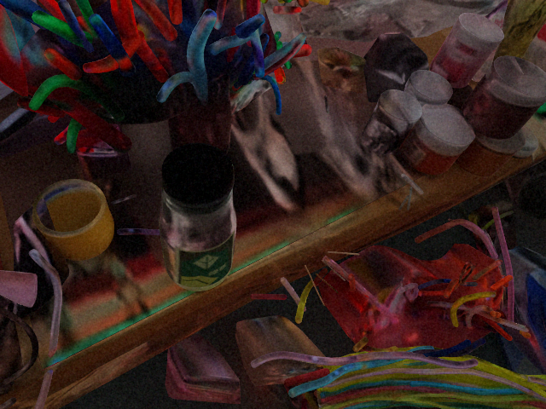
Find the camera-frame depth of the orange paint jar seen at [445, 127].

0.420 metres

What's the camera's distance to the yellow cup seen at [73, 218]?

0.336 metres

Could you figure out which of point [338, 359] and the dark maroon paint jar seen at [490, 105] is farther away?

the dark maroon paint jar seen at [490, 105]

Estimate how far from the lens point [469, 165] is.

0.458 metres

